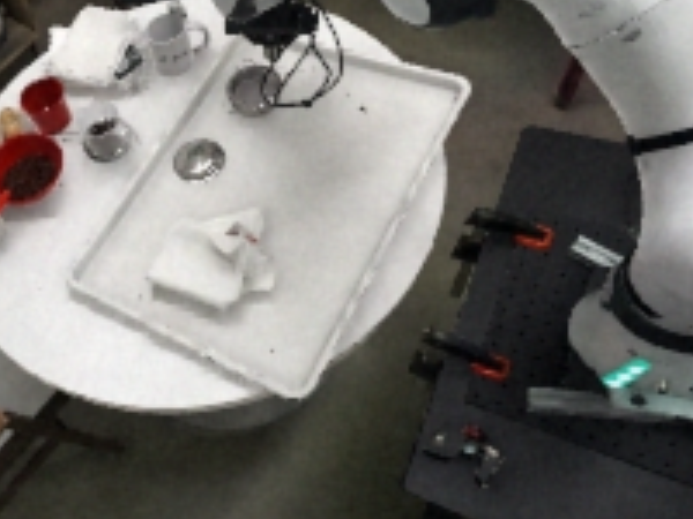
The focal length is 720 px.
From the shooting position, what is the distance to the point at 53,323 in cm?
112.7

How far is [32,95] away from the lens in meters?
1.300

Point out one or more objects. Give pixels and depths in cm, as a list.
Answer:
- white tray (372, 143): 131.8 cm
- white towel (226, 275): 112.9 cm

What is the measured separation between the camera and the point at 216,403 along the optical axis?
1083mm

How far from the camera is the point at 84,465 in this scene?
1.707m

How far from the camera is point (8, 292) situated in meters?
1.150

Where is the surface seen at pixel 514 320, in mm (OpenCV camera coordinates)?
(184, 80, 1075)

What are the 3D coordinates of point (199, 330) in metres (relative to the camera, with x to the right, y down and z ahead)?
(-0.248, 0.115, 1.132)

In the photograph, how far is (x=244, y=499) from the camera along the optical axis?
5.597ft

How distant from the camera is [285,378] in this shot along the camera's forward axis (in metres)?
1.104

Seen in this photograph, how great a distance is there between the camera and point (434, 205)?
1.267 metres
